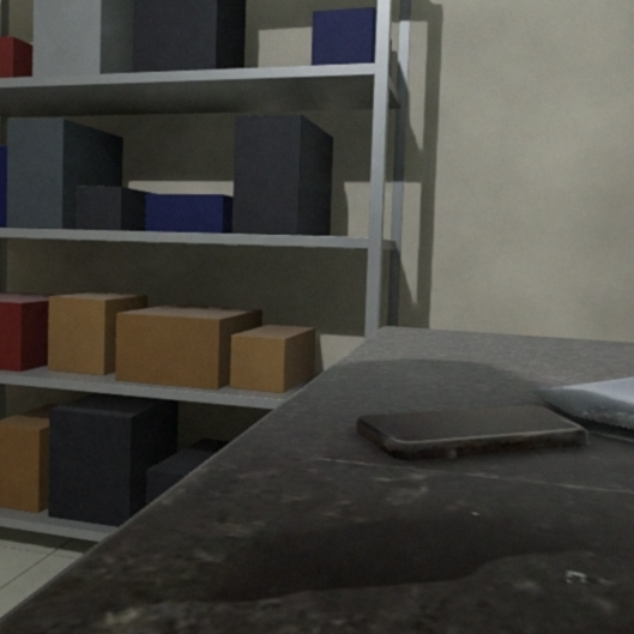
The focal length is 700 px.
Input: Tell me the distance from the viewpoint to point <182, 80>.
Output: 168cm
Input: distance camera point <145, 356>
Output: 181cm
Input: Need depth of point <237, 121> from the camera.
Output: 169cm
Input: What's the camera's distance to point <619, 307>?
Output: 186cm
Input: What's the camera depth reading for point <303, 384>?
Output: 190cm
